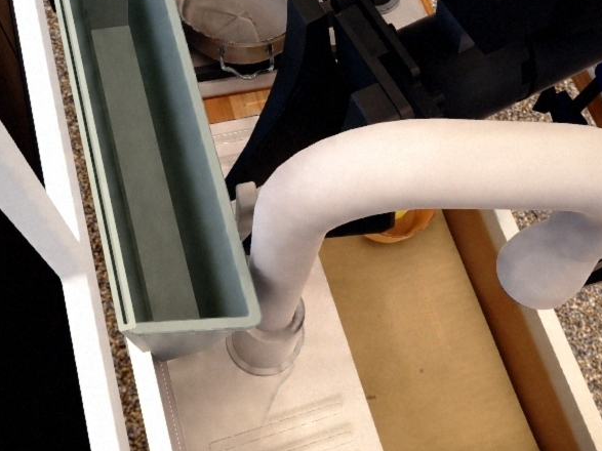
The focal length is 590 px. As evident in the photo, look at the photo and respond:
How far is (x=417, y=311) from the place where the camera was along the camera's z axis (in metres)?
0.497

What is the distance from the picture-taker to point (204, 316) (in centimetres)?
31.4

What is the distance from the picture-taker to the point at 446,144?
15.7 cm

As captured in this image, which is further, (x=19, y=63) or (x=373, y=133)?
(x=19, y=63)

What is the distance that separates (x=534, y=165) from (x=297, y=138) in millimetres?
170

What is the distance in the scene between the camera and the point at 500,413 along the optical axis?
18.53 inches

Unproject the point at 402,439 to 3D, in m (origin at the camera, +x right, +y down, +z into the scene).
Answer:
(0.079, 0.167, 0.461)

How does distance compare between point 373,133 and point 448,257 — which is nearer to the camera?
point 373,133

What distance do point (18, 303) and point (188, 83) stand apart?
0.464 m

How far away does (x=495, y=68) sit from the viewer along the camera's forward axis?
26.3cm

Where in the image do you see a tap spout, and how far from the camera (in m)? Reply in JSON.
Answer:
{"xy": [382, 167], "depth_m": 0.158}

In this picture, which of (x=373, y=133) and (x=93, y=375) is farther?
(x=373, y=133)

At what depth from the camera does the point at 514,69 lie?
26.6 cm

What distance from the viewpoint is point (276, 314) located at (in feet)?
0.891

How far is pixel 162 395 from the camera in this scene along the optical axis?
281 millimetres

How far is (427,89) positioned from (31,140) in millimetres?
817

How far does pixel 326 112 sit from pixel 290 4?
0.066 meters

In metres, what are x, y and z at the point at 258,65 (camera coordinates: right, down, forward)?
(-0.030, -0.117, 0.432)
